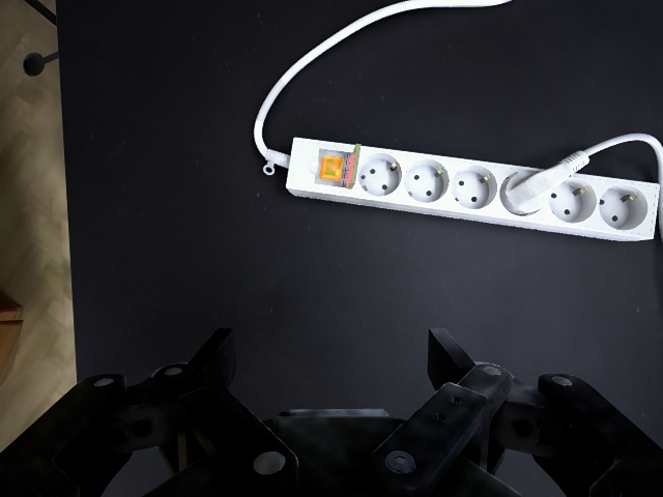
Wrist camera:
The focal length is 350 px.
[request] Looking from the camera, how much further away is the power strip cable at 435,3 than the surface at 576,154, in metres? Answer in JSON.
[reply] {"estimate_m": 0.065}
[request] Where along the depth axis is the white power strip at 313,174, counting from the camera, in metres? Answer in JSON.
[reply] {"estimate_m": 0.319}
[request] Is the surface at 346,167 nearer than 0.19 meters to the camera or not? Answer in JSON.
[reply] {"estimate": false}
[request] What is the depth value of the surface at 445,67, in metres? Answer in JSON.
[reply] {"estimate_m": 0.354}
